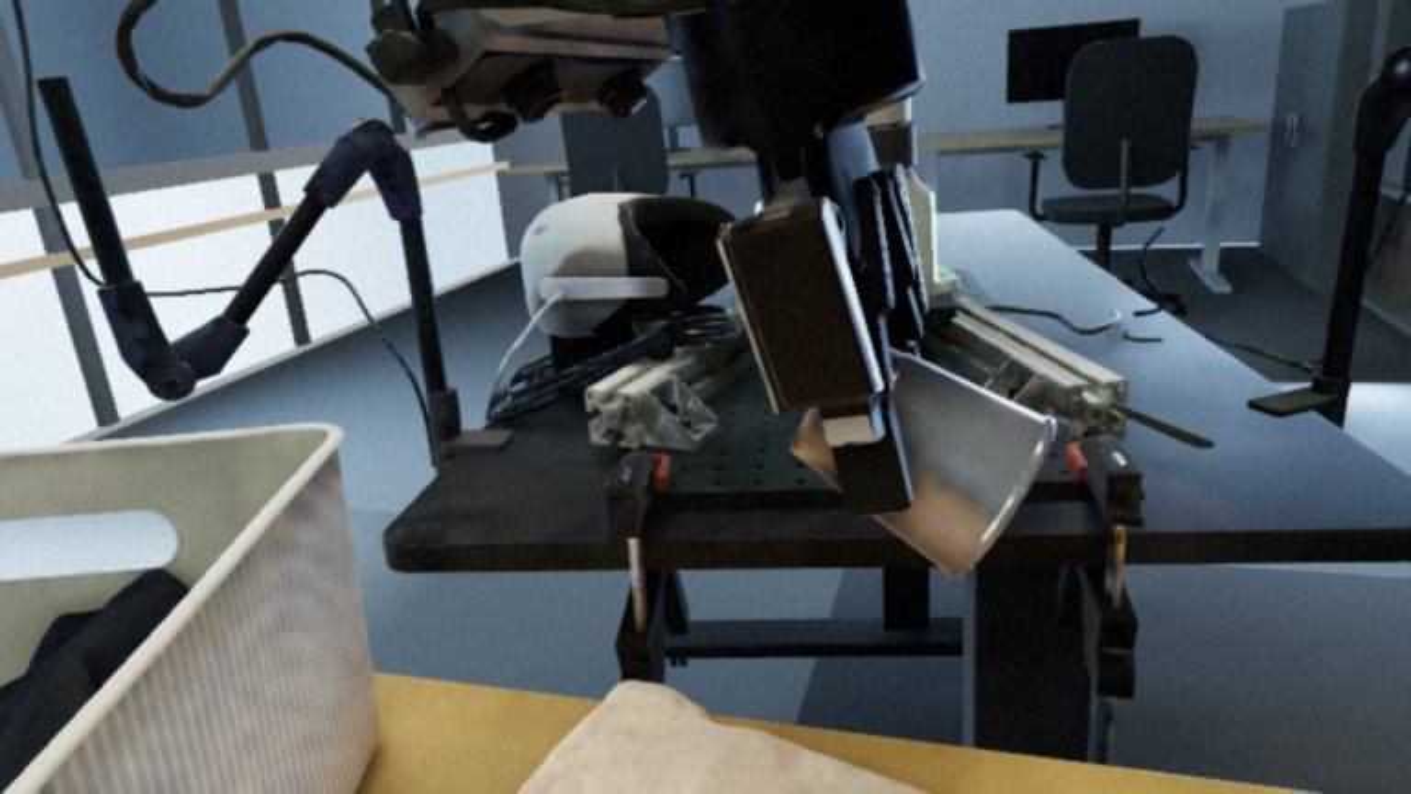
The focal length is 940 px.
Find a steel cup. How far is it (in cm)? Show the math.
Location: (969, 478)
Endpoints: (905, 541), (976, 384)
Apparent span = √((976 - 905)² + (541 - 384)²) = 172 px
Real span ≈ 5.8 cm
Distance = focal length · real span / apparent span = 940 · 5.8 / 172 = 31.7 cm
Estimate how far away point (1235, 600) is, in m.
1.936
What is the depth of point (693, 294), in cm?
81.3
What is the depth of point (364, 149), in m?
0.603
